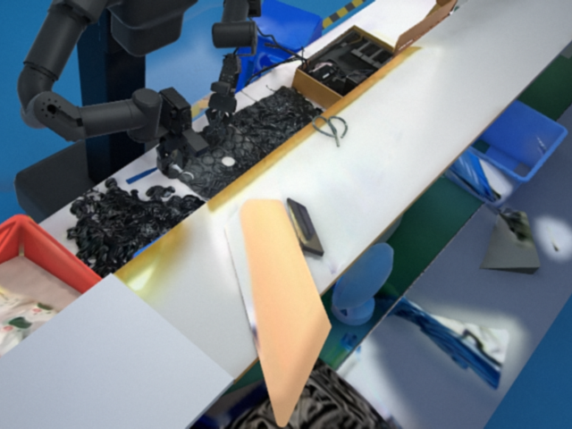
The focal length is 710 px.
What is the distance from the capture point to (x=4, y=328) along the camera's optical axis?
5.135 ft

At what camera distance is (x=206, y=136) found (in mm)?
2106

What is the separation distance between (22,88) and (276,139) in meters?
0.814

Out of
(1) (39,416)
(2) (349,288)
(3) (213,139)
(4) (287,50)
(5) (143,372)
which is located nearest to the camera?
(1) (39,416)

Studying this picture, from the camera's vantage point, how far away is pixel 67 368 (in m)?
1.247

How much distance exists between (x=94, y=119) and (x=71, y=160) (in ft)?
3.483

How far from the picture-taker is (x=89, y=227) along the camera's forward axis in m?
1.863

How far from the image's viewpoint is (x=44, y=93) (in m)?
1.577

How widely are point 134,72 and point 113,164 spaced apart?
0.378 meters

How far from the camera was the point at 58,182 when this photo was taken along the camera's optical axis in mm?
2603

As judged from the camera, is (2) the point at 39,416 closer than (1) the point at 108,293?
Yes

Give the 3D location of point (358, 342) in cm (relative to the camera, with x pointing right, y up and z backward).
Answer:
(18.6, -32.7, -180.5)

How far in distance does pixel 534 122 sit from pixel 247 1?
0.973 meters

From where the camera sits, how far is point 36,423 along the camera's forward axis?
1180 mm

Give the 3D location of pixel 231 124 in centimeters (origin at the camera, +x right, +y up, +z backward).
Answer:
(-16.9, 28.0, -221.3)

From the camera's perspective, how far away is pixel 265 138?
2184 mm

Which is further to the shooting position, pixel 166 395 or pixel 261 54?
pixel 261 54

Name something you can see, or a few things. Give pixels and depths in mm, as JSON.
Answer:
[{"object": "scissors", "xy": [334, 132], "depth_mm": 1717}]
